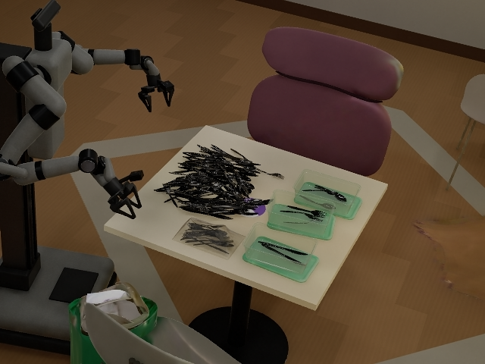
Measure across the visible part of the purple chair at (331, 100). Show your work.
Physical size ~ 59.7 cm
Opposite edges: (259, 83), (389, 115)
Apparent size = sqrt((389 - 259)**2 + (115 - 83)**2) = 134 px
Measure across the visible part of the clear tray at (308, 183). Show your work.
Physical size ~ 22.6 cm
Opposite edges: (300, 175), (353, 202)
Apparent size = sqrt((353 - 300)**2 + (202 - 175)**2) = 59 px
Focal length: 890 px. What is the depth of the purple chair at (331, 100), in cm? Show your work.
Depth = focal length * physical size / apparent size = 890 * 59.7 / 134 = 396.5 cm
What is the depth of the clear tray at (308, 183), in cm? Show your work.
Depth = focal length * physical size / apparent size = 890 * 22.6 / 59 = 340.9 cm
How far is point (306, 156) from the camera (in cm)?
402.3
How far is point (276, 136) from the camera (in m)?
4.028
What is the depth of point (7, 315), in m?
3.461
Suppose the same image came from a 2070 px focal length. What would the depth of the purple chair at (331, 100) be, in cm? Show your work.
Depth = focal length * physical size / apparent size = 2070 * 59.7 / 134 = 922.2 cm
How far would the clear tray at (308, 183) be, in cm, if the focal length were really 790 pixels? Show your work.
Depth = focal length * physical size / apparent size = 790 * 22.6 / 59 = 302.6 cm
